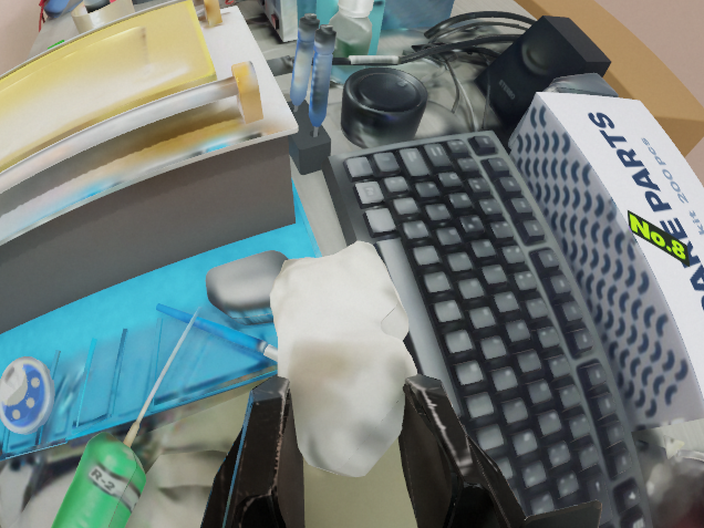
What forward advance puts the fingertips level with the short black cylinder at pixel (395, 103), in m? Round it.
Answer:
0.22 m
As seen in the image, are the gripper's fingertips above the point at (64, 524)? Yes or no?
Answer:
yes
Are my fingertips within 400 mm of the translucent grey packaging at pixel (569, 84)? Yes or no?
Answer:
yes
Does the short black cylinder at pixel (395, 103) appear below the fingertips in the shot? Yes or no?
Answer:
no
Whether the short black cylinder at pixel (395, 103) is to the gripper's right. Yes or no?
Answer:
yes
